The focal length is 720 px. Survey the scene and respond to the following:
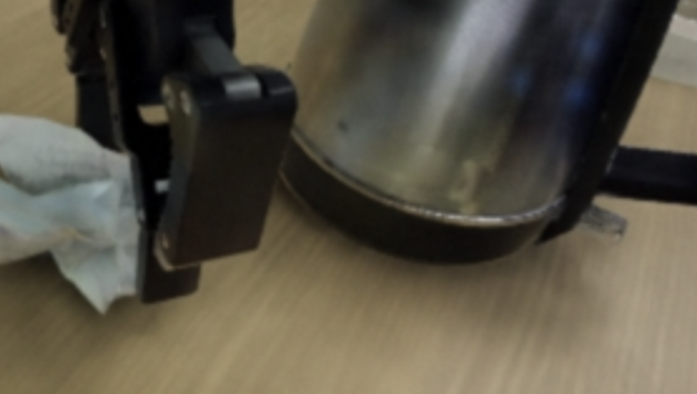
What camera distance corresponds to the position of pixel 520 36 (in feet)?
0.86

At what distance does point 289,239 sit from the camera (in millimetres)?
312

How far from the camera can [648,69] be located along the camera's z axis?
0.951 ft

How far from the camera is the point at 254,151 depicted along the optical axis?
0.18 metres

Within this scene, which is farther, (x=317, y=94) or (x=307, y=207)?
(x=307, y=207)

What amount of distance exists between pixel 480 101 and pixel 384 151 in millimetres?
39

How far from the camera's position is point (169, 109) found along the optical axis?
176 millimetres

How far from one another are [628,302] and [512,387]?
8.5cm

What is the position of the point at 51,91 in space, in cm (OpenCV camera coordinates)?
(-14.9, -5.3, 34.3)

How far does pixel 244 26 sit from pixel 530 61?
0.22 metres

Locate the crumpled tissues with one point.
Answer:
[83, 191]

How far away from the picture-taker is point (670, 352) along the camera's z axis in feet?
1.07

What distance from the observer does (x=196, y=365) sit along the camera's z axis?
25.0cm

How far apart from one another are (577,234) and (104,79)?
0.762ft

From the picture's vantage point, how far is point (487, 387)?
0.28 metres

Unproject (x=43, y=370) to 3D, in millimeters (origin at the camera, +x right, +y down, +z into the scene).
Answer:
(-103, 59, 229)
